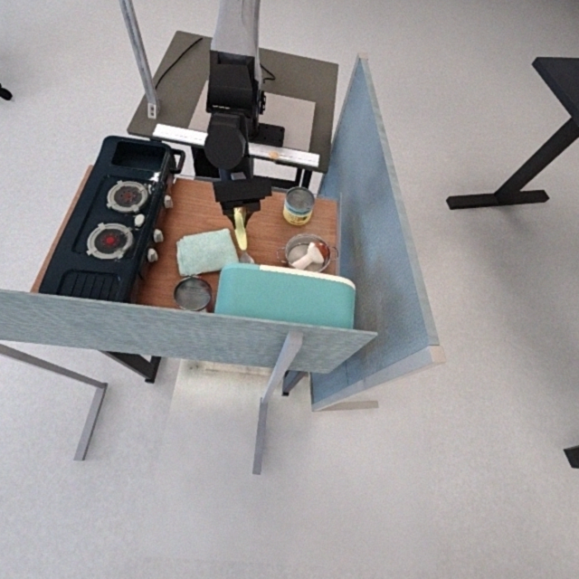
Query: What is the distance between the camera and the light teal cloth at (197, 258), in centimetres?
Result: Looks like 67.1 cm.
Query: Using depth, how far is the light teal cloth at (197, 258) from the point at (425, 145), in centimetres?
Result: 189.9 cm
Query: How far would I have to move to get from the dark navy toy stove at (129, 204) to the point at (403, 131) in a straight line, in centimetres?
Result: Around 192.0 cm.
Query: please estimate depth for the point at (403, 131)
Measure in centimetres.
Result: The point at (403, 131) sits about 203.9 cm away.
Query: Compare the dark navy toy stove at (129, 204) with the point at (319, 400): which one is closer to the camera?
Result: It looks like the dark navy toy stove at (129, 204) is nearer.
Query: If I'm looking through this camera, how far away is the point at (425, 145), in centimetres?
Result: 201.1 cm or so.
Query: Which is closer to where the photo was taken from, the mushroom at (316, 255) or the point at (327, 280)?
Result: That would be the point at (327, 280).
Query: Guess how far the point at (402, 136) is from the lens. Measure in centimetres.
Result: Depth: 202.0 cm.
